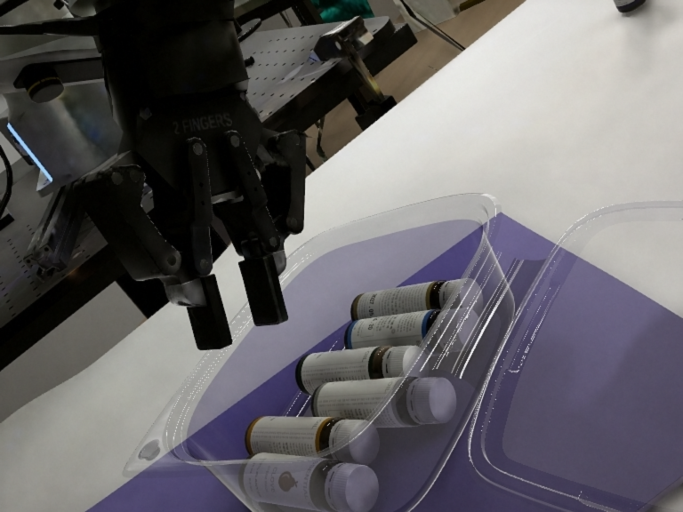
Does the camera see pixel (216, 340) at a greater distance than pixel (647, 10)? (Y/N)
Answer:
N
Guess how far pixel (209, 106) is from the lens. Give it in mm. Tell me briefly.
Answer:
469 mm or so.
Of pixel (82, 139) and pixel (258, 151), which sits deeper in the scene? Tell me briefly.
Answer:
The more distant is pixel (82, 139).
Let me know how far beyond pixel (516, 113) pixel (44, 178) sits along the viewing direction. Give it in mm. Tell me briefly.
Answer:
Estimated 358 mm.
